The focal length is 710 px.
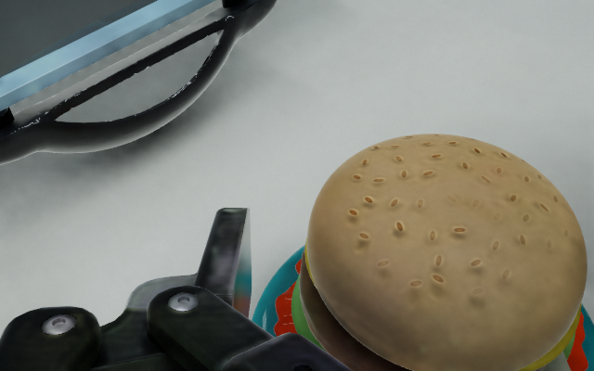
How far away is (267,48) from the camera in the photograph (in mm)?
315

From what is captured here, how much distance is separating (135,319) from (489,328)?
2.79 inches

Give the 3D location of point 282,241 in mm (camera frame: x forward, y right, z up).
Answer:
(242, -5, -19)

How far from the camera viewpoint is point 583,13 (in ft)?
1.068

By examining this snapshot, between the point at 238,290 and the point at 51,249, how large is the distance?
0.135 metres

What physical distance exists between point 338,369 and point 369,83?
21.8 cm

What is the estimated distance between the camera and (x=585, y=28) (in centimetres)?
31.8

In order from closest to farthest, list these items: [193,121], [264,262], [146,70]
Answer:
[264,262] → [193,121] → [146,70]

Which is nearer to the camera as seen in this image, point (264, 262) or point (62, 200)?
point (264, 262)

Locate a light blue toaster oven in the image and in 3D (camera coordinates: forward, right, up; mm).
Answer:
(27, 65), at (234, -88, 39)

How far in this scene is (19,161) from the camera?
27.3 centimetres

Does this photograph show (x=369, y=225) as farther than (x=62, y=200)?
No

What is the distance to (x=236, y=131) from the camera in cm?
28.0

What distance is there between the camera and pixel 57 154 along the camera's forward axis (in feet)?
0.902

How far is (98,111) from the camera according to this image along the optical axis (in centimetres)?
29.1

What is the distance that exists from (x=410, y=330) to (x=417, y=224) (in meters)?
0.023

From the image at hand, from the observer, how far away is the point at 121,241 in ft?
0.803

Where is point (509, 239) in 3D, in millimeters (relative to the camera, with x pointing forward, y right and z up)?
(152, 45, -12)
